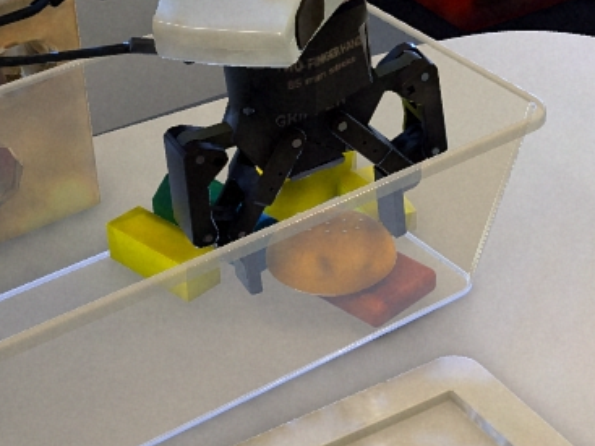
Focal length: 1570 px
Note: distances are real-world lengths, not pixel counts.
I'd like to know the distance between the spot at pixel (540, 80) and the spot at pixel (307, 407). Tell me briefly.
Answer:
Around 36.1 cm.
The spot at pixel (378, 351) is how far from the camera? Tell me briefly.
Answer:
81.0 cm from the camera.
What's the camera's distance to the spot at pixel (316, 46)? Answer in a sentence.
Answer:
That's 72.8 cm.
In this image, is the spot at pixel (540, 80) over 200 cm away from the camera?
Answer:
Nope.
